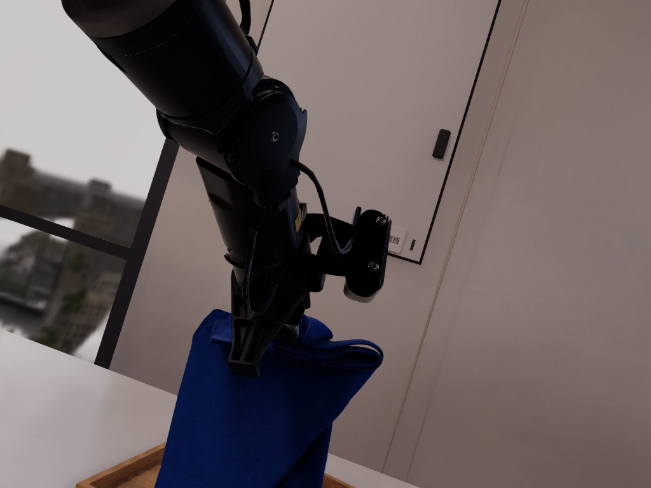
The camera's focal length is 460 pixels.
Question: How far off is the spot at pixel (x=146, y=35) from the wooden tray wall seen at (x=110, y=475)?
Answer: Roughly 49.0 cm.

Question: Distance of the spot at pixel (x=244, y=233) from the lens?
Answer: Roughly 29.1 cm.

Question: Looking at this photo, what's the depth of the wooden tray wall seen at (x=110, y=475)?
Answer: Roughly 49.8 cm.

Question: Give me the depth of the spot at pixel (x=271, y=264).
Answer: Roughly 31.5 cm.

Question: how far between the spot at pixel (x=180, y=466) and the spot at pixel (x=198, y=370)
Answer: Roughly 9.2 cm.

